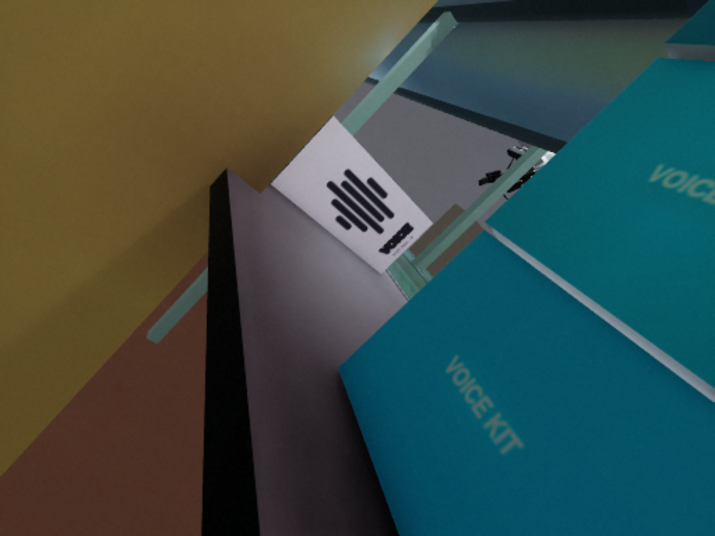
[request] Tell me the distance from the viewpoint to the closed white box seen at (360, 221).
(1) 57.5cm
(2) 98.3cm
[reply] (1) 57.5cm
[request] how far is the surface at (570, 271) from the closed white box seen at (360, 221) in real life
(1) 42.2cm
(2) 22.3cm
[reply] (1) 42.2cm
[request] Would the surface at (626, 434) be farther from the viewpoint than the surface at (500, 272)?
(1) No
(2) Yes
[reply] (1) No
[request] Check which of the surface at (334, 211) and the surface at (570, 271) is farther from the camera.
(1) the surface at (570, 271)
(2) the surface at (334, 211)
[reply] (2) the surface at (334, 211)
